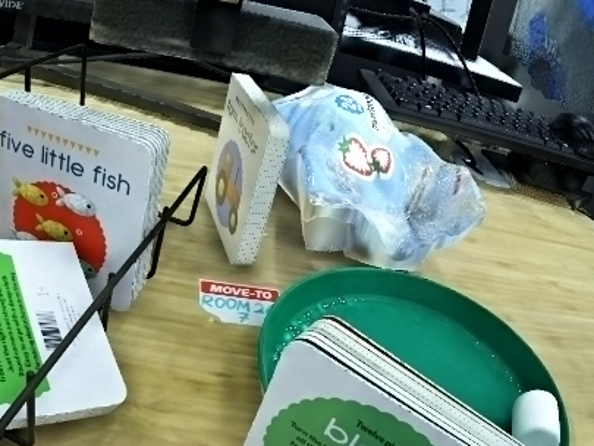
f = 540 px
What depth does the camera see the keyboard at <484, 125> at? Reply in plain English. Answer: Looking through the camera, the keyboard at <484, 125> is about 56.6 cm away.
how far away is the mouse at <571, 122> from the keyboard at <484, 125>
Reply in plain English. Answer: The estimated distance from the mouse at <571, 122> to the keyboard at <484, 125> is 13.6 cm.
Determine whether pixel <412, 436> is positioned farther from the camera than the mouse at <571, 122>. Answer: No.
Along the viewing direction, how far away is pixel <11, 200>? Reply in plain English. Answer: In camera coordinates, pixel <11, 200> has a depth of 25.9 cm.
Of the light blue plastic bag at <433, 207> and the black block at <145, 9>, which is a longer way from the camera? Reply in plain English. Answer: Between the light blue plastic bag at <433, 207> and the black block at <145, 9>, the one lying at greater depth is the light blue plastic bag.
